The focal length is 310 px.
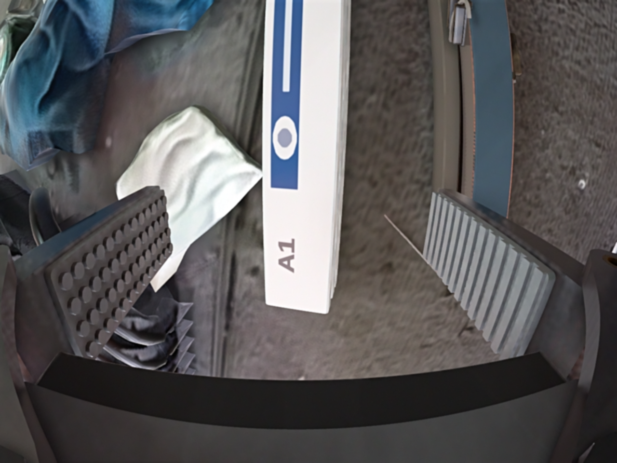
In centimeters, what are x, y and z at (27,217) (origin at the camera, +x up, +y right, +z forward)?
(1.4, -28.3, 22.8)

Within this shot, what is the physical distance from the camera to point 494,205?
0.376 ft

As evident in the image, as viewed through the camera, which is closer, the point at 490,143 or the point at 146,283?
the point at 146,283

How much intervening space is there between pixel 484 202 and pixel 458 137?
3.2 cm

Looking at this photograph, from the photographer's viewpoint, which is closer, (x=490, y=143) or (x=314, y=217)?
(x=490, y=143)

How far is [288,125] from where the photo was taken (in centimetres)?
12.6

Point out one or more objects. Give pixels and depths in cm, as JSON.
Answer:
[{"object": "long blue strip", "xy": [484, 137], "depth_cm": 10.6}, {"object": "long white bar", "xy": [302, 74], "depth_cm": 11.7}]

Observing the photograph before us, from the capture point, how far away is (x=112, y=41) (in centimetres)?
15.4

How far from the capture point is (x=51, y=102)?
15.2cm

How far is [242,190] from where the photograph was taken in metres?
0.175

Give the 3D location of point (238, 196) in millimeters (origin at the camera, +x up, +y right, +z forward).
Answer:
(20, -40, 176)

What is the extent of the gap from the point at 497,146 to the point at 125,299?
13.4 cm

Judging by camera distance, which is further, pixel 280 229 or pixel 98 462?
pixel 280 229

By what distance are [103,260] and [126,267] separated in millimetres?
10

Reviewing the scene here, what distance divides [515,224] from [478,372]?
0.053m

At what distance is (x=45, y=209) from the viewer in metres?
0.156

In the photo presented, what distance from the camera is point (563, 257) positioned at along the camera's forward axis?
4.6cm

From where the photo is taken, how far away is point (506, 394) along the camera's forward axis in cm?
2.1
